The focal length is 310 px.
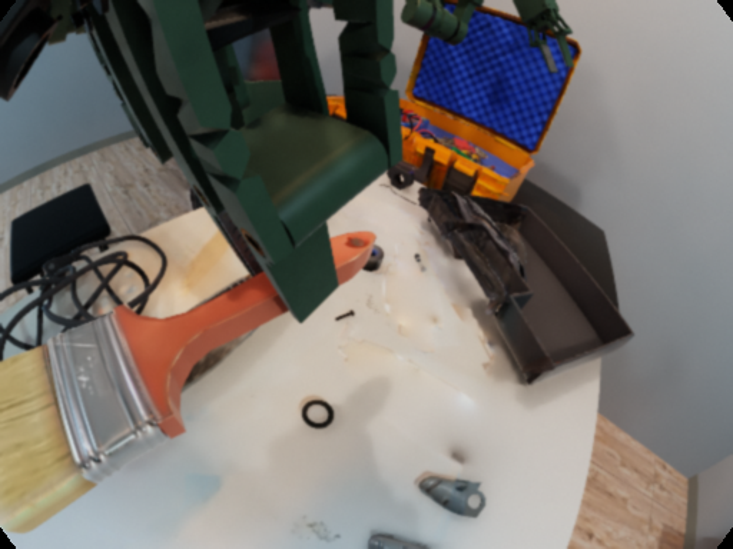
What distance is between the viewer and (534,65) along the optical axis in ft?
1.877

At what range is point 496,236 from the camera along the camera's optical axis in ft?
1.092

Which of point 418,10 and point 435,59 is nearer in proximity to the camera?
point 418,10

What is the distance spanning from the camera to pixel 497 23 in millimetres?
567

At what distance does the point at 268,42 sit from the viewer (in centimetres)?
43.1

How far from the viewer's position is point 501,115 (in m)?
0.693

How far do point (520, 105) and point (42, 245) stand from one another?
4.589ft

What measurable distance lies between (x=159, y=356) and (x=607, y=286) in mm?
776

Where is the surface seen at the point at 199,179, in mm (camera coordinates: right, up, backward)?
(-30, 17, -47)

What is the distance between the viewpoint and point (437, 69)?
2.408ft

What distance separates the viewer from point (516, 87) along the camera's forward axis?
0.636 meters

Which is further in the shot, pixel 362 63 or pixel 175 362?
pixel 175 362

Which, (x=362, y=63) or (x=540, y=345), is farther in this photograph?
(x=540, y=345)

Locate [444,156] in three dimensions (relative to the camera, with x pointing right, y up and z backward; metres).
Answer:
(0.132, 0.199, -0.480)

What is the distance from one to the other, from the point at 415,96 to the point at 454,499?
3.221 feet

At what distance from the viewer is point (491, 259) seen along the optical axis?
13.27 inches

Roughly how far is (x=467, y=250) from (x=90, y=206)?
1.089 metres
